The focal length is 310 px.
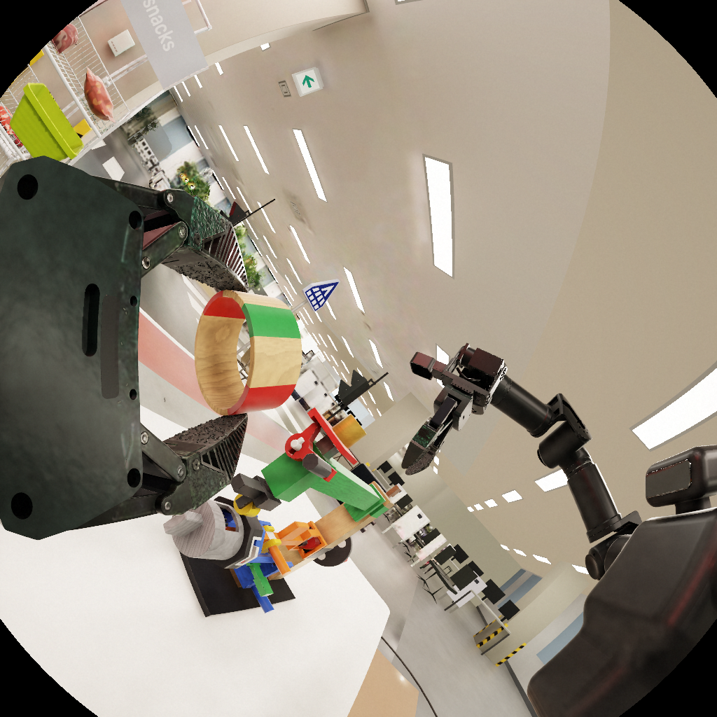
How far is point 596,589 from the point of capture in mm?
280

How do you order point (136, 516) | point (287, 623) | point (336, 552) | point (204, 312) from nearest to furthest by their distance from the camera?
point (136, 516) < point (204, 312) < point (287, 623) < point (336, 552)

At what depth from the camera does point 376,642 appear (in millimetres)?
491

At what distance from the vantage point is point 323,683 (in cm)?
26.4

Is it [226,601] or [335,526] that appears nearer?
[226,601]

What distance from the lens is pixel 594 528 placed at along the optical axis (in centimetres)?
43.5

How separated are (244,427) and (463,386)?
0.443 meters

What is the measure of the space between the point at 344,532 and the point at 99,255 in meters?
0.470

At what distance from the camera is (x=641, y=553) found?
24.7 cm

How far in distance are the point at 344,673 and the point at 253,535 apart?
372 millimetres

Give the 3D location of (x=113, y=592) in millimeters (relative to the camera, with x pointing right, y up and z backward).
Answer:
(-227, -216, -156)

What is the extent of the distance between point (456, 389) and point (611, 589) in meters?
0.449

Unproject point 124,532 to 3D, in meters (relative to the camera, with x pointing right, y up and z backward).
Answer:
(-0.258, -0.192, -0.228)

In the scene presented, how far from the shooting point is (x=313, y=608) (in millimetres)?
441

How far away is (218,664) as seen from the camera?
0.596ft

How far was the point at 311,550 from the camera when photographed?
0.396 metres

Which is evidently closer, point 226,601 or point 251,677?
point 251,677
